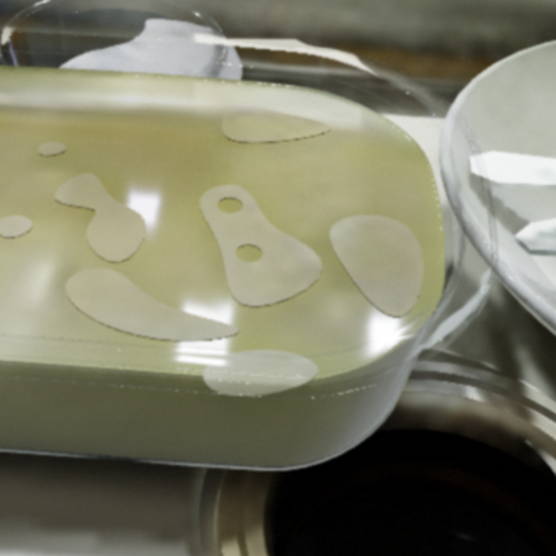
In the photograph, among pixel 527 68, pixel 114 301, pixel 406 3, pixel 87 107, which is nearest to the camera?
pixel 114 301

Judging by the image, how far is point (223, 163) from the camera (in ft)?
0.96

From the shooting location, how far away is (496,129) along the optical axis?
0.35m

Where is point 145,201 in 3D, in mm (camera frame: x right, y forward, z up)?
(-36, 275, 21)

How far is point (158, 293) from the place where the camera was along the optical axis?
0.810 ft

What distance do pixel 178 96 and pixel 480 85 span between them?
109mm

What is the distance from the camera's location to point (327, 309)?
9.73 inches

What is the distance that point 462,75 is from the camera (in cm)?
41.9

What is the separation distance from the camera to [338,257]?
260 millimetres

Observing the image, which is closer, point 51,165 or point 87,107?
point 51,165

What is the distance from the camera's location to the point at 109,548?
242mm

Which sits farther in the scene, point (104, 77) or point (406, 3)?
point (406, 3)

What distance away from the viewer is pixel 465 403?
29.0cm

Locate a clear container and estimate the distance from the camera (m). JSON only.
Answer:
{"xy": [354, 211], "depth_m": 0.279}

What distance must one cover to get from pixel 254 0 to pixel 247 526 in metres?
0.24

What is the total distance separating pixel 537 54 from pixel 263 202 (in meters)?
0.15

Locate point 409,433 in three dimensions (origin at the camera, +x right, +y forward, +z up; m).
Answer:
(0.038, 0.298, -0.045)

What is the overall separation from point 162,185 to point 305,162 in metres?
0.04
